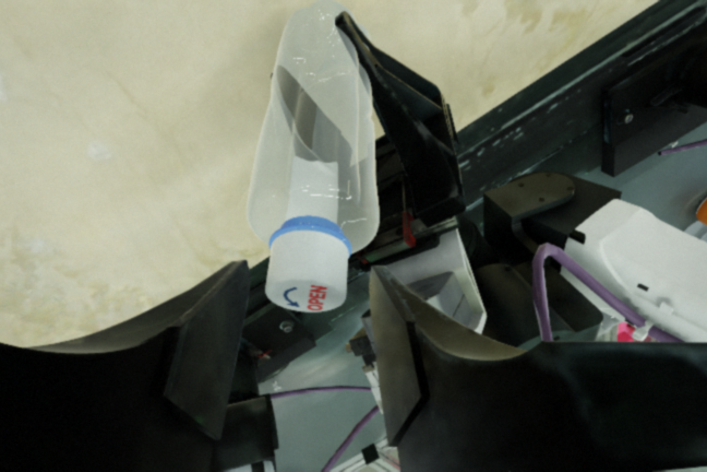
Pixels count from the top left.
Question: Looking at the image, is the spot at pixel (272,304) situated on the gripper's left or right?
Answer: Left for the spot at pixel (272,304).

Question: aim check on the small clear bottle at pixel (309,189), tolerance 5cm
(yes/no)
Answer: Yes

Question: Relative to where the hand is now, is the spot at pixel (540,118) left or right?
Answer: The spot at pixel (540,118)? right.

